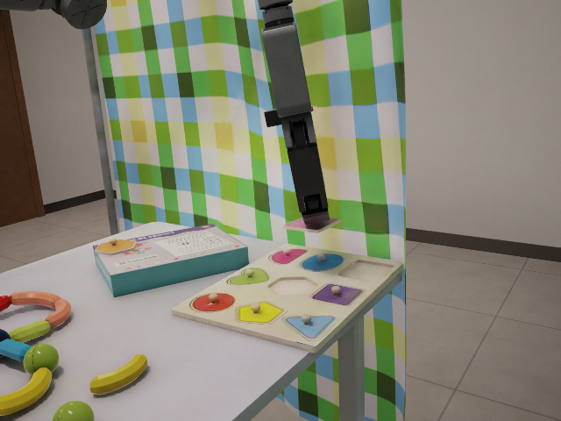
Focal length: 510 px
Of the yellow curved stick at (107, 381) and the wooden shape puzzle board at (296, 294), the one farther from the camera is the wooden shape puzzle board.
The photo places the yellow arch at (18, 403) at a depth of 20 inches.
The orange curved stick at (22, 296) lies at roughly 28 inches from the camera.
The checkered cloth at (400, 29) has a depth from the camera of 27 inches.
